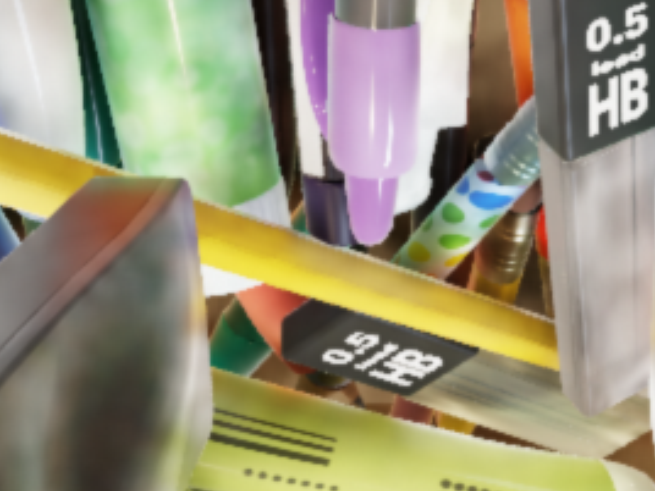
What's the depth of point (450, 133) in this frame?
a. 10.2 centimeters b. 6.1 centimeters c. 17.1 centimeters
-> c
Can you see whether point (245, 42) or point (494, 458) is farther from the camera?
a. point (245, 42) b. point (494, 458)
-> b
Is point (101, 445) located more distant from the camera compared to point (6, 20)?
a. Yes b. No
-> b
